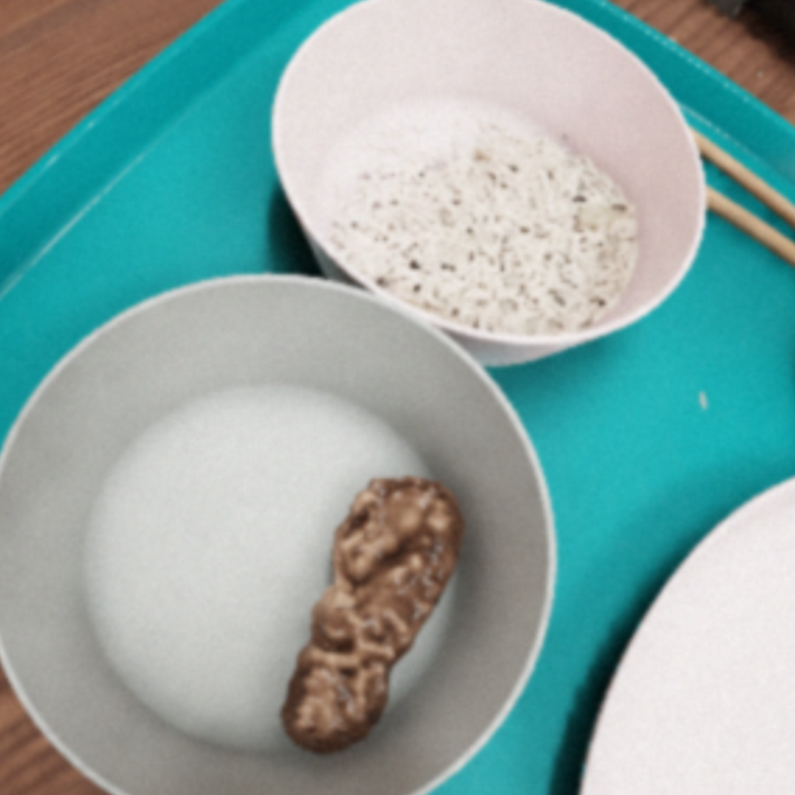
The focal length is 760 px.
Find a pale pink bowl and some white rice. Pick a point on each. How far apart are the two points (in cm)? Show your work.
Pale pink bowl: pixel (410, 82), depth ≈ 23.3 cm
White rice: pixel (541, 219), depth ≈ 21.6 cm
Gap in the image plane ≈ 6.1 cm
Depth gap = 23.3 - 21.6 = 1.7 cm
Distance = √(gap in the image plane² + depth gap²) = √(6.1² + 1.7²) = 6.3 cm
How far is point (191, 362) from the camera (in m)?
0.18
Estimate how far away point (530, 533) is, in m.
0.15
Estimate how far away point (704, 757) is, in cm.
16.9
